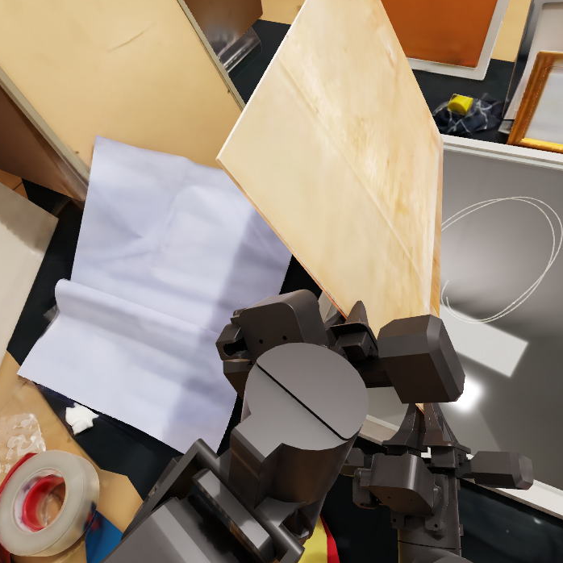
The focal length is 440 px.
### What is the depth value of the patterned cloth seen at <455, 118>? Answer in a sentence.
The distance between the lens and the patterned cloth seen at <455, 118> is 921 mm.

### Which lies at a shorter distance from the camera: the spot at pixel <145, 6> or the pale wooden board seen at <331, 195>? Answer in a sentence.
Of the spot at pixel <145, 6> and the pale wooden board seen at <331, 195>, the lower depth value goes to the pale wooden board seen at <331, 195>.

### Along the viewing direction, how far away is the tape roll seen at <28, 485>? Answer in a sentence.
The tape roll seen at <28, 485> has a depth from the camera of 593 mm.

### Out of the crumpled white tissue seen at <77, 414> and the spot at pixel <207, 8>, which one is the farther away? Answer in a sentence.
Measured from the camera, the farther of the crumpled white tissue seen at <77, 414> and the spot at pixel <207, 8> is the spot at pixel <207, 8>.

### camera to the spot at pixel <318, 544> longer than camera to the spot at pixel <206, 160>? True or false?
False.

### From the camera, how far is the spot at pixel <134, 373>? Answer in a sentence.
The z-distance from the camera to the spot at pixel <134, 373> is 701 mm.

